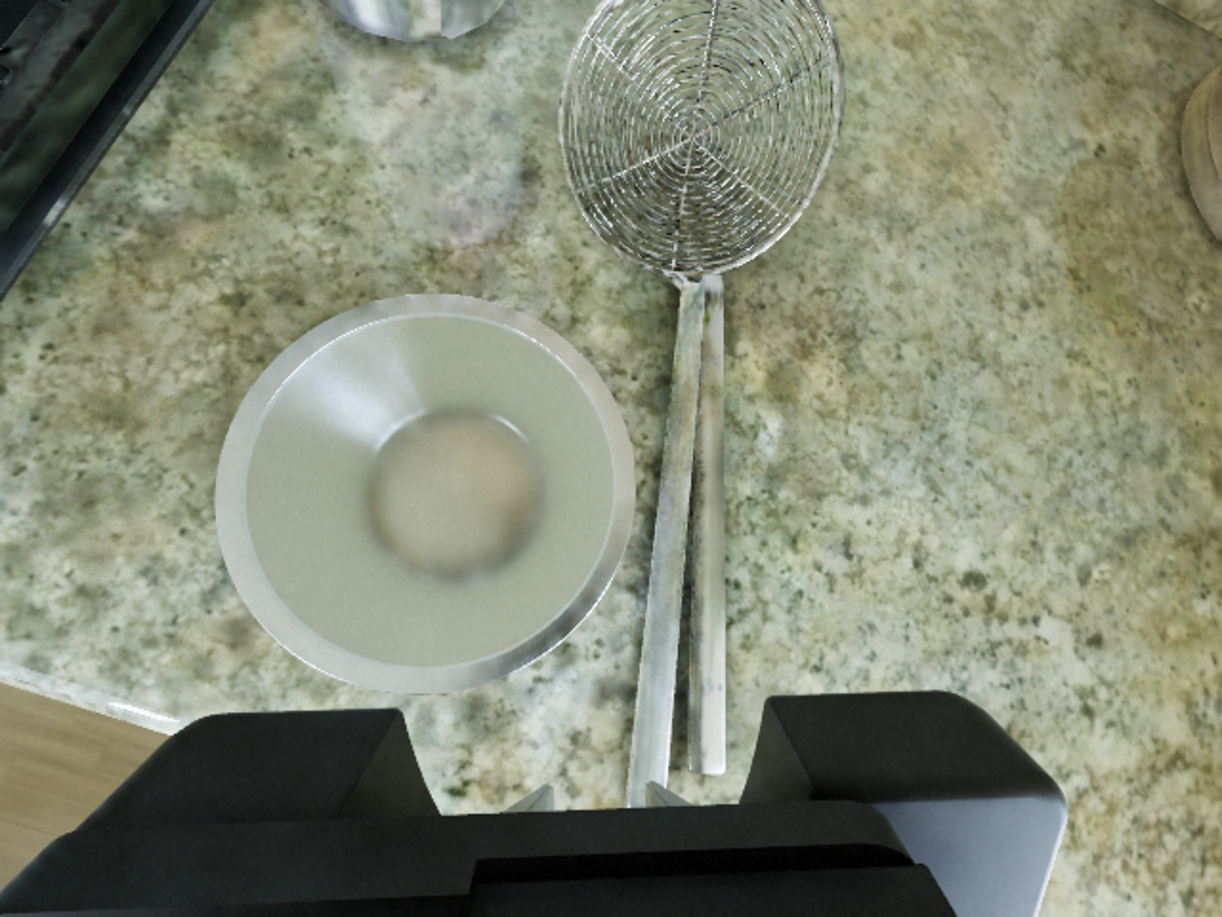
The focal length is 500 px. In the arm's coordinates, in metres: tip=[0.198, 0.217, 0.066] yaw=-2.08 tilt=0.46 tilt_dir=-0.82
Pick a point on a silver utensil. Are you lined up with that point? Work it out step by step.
Silver utensil: at (659, 671)
Going straight down, the gripper lands at: (571, 699)
Offset right in the picture ≈ 0.037 m
Offset up in the picture ≈ 0.014 m
Picture right, in the arm's axes = (cos(yaw), sin(yaw)) = (cos(-2.08), sin(-2.08)) = (-0.487, -0.873)
Picture up, in the arm's axes = (-sin(yaw), cos(yaw)) = (0.873, -0.487)
Move = offset right × picture right + offset up × picture up = 0.037 × (-0.487, -0.873) + 0.014 × (0.873, -0.487) = (-0.006, -0.039) m
Goal = tip + move = (0.198, 0.217) + (-0.006, -0.039) = (0.192, 0.178) m
Distance to move = √((-0.006)² + (-0.039)²) = 0.039 m
Lined up (within 0.02 m)? 0.039 ≥ 0.02, so no
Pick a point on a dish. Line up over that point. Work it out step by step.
Dish: at (447, 507)
Going straight down, the gripper lands at: (571, 699)
Offset right in the picture ≈ -0.054 m
Offset up in the picture ≈ 0.086 m
Picture right, in the arm's axes = (cos(yaw), sin(yaw)) = (cos(-2.08), sin(-2.08)) = (-0.487, -0.873)
Picture up, in the arm's axes = (-sin(yaw), cos(yaw)) = (0.873, -0.487)
Move = offset right × picture right + offset up × picture up = -0.054 × (-0.487, -0.873) + 0.086 × (0.873, -0.487) = (0.101, 0.005) m
Goal = tip + move = (0.198, 0.217) + (0.101, 0.005) = (0.299, 0.222) m
Distance to move = √(0.101² + 0.005²) = 0.101 m
Lined up before moving (within 0.02 m)? 0.101 ≥ 0.02, so no
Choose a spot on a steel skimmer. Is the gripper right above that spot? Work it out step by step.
Steel skimmer: at (711, 566)
Going straight down, the gripper lands at: (571, 699)
Offset right in the picture ≈ 0.063 m
Offset up in the picture ≈ 0.057 m
Picture right, in the arm's axes = (cos(yaw), sin(yaw)) = (cos(-2.08), sin(-2.08)) = (-0.487, -0.873)
Picture up, in the arm's axes = (-sin(yaw), cos(yaw)) = (0.873, -0.487)
Move = offset right × picture right + offset up × picture up = 0.063 × (-0.487, -0.873) + 0.057 × (0.873, -0.487) = (0.019, -0.083) m
Goal = tip + move = (0.198, 0.217) + (0.019, -0.083) = (0.217, 0.134) m
Distance to move = √(0.019² + (-0.083)²) = 0.085 m
Lined up (within 0.02 m)? 0.085 ≥ 0.02, so no
